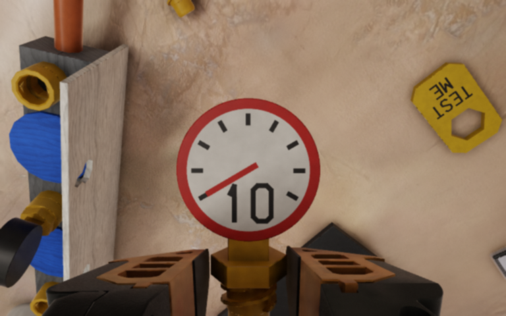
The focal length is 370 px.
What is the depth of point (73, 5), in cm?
25.9
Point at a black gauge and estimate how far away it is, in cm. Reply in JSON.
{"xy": [24, 229], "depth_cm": 26.7}
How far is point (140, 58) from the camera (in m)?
0.325
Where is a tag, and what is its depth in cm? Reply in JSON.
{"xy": [456, 87], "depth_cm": 32.2}
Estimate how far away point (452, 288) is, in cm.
44.8
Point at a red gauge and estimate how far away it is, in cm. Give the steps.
Location: (273, 161)
Edges: (203, 225), (319, 181)
Span in pixels = √((319 - 203)² + (225 - 181)²) = 124 px
Actual span ≈ 4.1 cm
Distance = focal length × actual span / span in pixels = 370 × 4.1 / 124 = 12.2 cm
